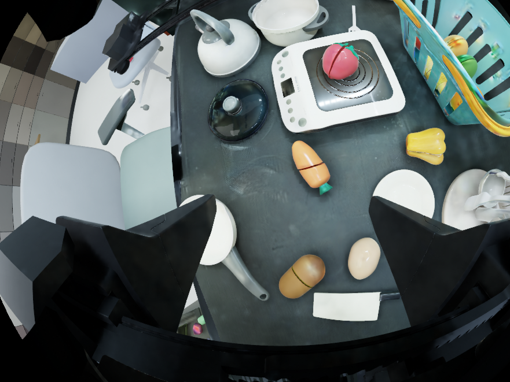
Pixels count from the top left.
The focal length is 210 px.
end effector tip to the white pot near 278,22 distance	0.393 meters
TCP to the toy kiwi near 307,265 along tool axis	0.091 meters
shift to point the jaws at the toy kiwi near 307,265	0.028 meters right, then 0.143 meters down
the pot lid near 227,107 side-to-side offset from the fingertips	0.091 meters left
